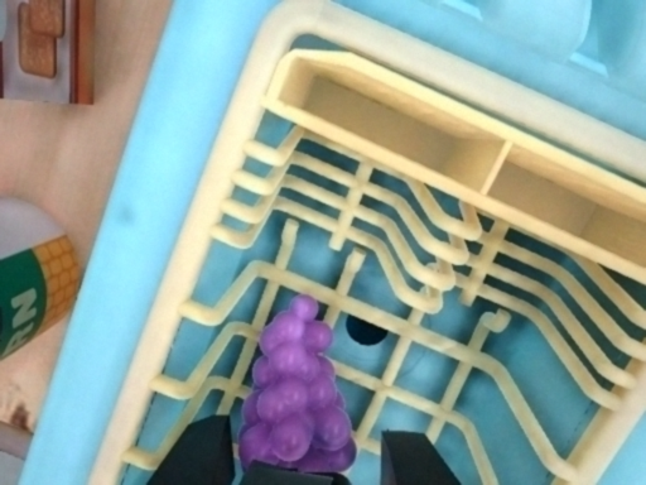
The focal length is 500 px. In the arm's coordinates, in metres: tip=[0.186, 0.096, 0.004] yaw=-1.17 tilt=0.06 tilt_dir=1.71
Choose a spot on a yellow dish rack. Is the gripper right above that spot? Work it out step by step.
Yellow dish rack: pixel (589, 202)
Spot straight below the gripper: (312, 406)
Error right in the image ~ 0.090 m
Error up in the image ~ 0.082 m
Image right, in the arm's axes = (cos(yaw), sin(yaw)) = (cos(-1.17), sin(-1.17)) = (0.390, -0.921)
Image up, in the arm's axes = (-sin(yaw), cos(yaw)) = (0.921, 0.390)
Move = error right * image right + error up * image up = 0.090 * (0.390, -0.921) + 0.082 * (0.921, 0.390) = (0.111, -0.051) m
Goal = tip + move = (0.186, 0.096) + (0.111, -0.051) = (0.297, 0.045) m
Length of the move = sqrt(0.111**2 + (-0.051)**2) = 0.122 m
Lined up (within 0.02 m)? 0.122 >= 0.02, so no
